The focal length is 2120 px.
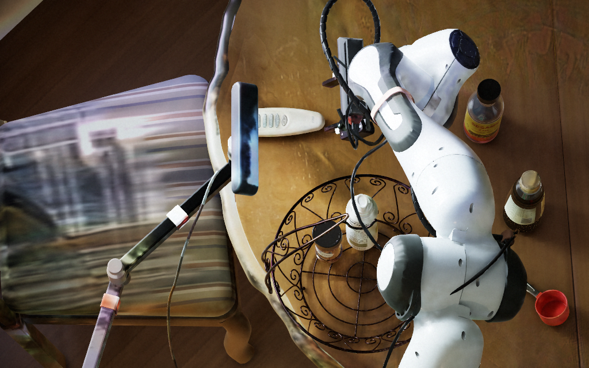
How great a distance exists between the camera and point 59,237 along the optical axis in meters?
3.929

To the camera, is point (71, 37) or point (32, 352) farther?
point (71, 37)

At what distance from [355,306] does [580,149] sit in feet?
1.560

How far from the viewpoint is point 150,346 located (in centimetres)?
434.3

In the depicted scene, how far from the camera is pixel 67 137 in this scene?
13.108ft

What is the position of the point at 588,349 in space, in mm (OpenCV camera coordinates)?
(493, 278, 3543)

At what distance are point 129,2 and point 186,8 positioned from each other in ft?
0.411

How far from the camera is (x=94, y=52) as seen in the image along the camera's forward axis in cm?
452.4

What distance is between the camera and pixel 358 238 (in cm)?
352.0

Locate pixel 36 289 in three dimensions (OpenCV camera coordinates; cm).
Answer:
(-47.6, 19.5, 390.7)

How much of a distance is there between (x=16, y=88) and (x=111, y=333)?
1.888 ft

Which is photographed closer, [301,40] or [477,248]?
[477,248]

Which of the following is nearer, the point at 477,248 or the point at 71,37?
the point at 477,248

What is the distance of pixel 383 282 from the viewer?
2997 mm

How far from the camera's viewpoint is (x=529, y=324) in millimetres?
3558

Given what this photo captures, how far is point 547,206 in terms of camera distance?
11.855 ft

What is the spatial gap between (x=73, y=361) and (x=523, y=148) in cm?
117.7
